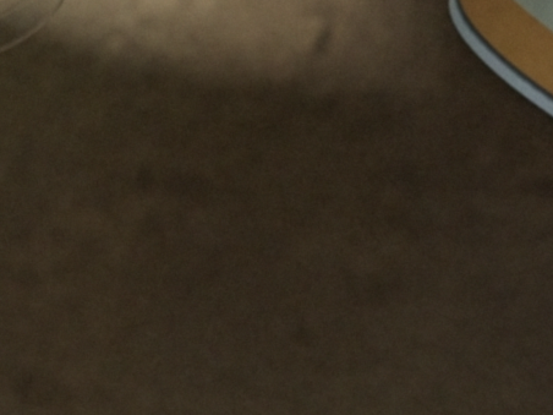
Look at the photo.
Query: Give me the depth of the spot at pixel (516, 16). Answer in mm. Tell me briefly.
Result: Looks like 235 mm.
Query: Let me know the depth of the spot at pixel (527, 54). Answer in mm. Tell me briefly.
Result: Approximately 238 mm.
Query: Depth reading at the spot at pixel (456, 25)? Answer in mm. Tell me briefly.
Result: It's about 251 mm away.
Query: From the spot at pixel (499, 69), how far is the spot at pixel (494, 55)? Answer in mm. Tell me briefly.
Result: About 3 mm apart.
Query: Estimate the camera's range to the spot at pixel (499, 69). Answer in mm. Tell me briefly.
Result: 245 mm.
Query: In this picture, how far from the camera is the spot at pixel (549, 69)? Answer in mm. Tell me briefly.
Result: 236 mm, roughly.
